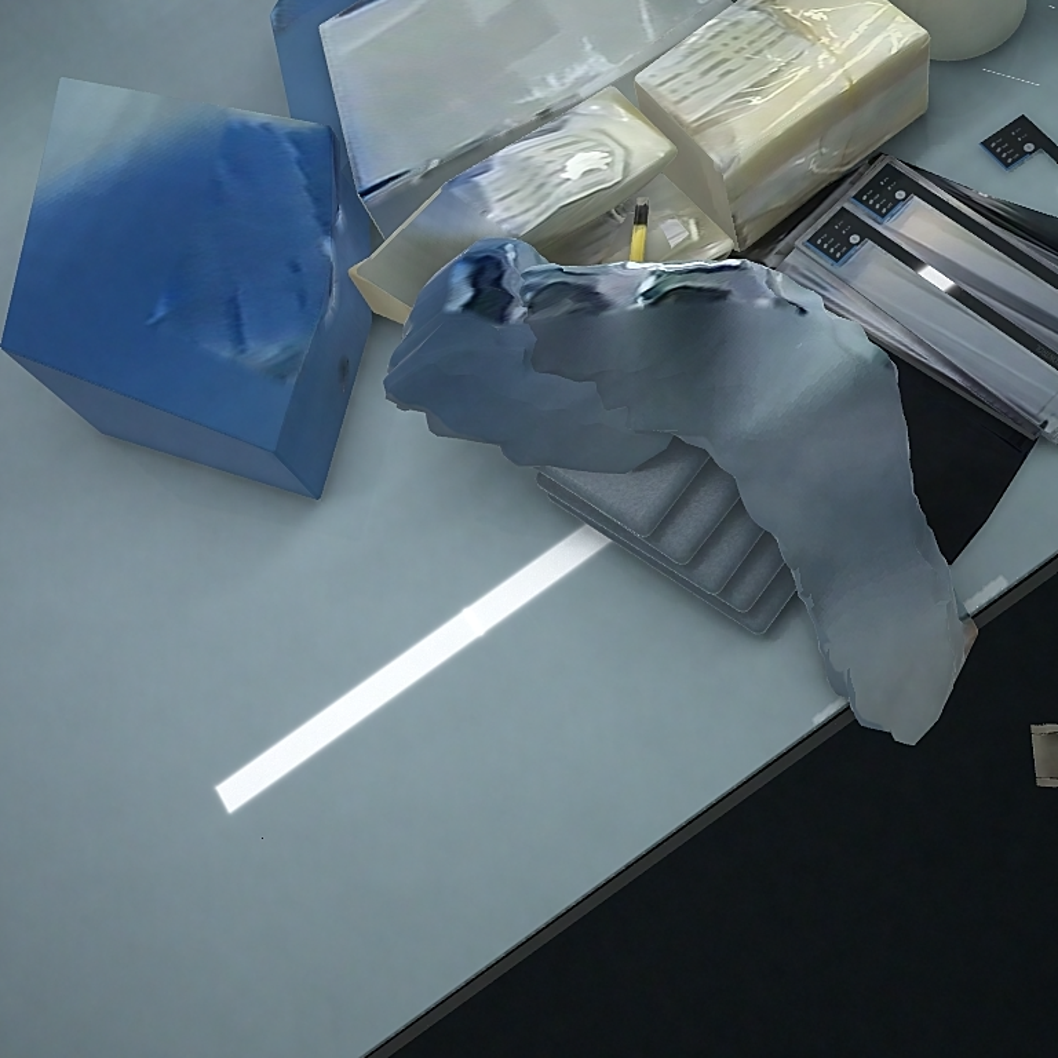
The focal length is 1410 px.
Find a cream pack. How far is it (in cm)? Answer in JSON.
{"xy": [551, 182], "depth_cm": 104.5}
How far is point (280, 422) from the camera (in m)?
1.068
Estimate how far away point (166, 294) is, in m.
1.104
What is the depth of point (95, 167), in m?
1.170
